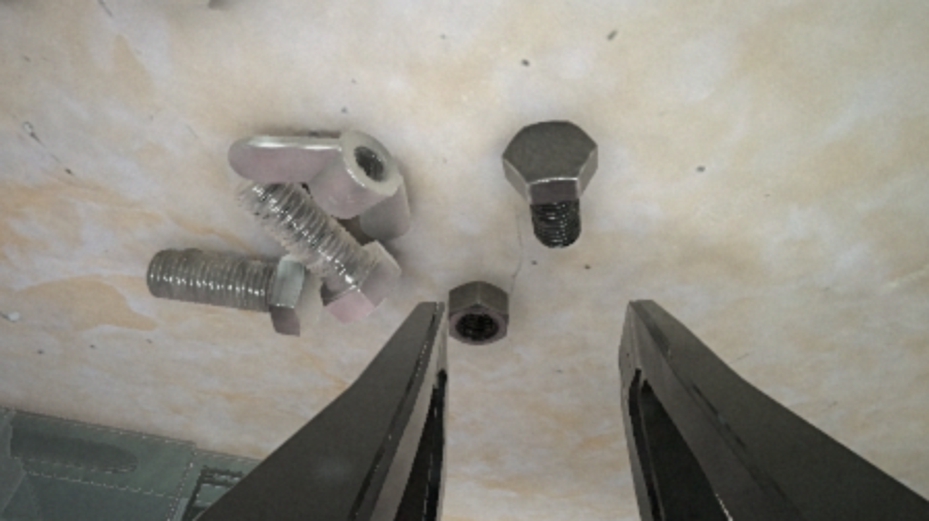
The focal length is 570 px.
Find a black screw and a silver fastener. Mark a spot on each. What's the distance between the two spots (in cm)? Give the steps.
Black screw: pixel (553, 154), depth ≈ 14.1 cm
Silver fastener: pixel (332, 170), depth ≈ 14.1 cm
Gap in the image plane ≈ 5.5 cm
Depth gap = 14.1 − 14.1 = 0.0 cm
Distance = √(gap in the image plane² + depth gap²) = √(5.5² + 0.0²) = 5.5 cm
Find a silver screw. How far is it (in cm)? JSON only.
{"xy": [172, 276], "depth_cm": 17.1}
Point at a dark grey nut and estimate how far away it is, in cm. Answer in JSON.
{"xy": [485, 325], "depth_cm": 20.0}
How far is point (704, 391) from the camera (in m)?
0.08
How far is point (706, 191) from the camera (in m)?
0.17
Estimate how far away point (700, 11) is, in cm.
13.1
